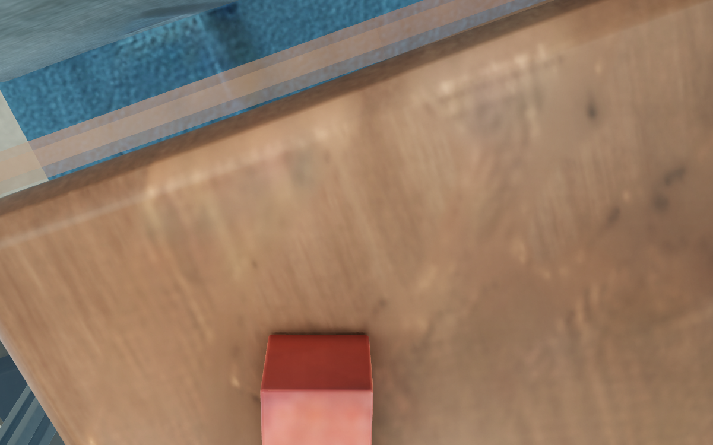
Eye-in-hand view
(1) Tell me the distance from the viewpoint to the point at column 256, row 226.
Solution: About 20 centimetres
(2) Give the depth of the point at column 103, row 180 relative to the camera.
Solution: About 20 centimetres
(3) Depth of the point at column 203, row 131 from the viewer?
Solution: About 21 centimetres
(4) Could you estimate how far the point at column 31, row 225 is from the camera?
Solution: About 20 centimetres
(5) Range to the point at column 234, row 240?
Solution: About 21 centimetres
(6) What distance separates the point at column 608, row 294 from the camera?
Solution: About 22 centimetres
